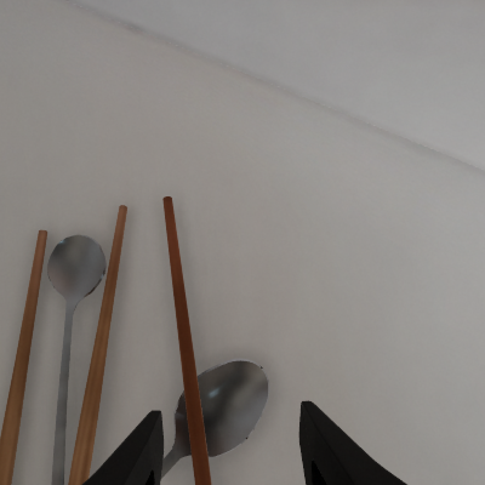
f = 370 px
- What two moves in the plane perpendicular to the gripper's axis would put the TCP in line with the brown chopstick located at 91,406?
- Shift 6.7 centimetres to the left and 5.1 centimetres down.
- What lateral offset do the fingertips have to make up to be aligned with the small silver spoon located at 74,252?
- 8.4 centimetres to the left, roughly.
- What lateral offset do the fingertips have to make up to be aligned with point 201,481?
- 1.2 centimetres to the left, roughly.
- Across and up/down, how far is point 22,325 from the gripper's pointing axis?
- The sideways and vertical offset from the gripper's axis to point 22,325 is 10.8 centimetres to the left and 1.9 centimetres down.
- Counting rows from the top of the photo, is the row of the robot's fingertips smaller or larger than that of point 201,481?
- The row number is smaller for the robot's fingertips.
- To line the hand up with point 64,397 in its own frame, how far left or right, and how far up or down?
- To line the gripper up with point 64,397 in its own frame, it should move 8.1 centimetres to the left and 4.7 centimetres down.
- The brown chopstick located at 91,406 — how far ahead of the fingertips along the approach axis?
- Approx. 6.2 centimetres.
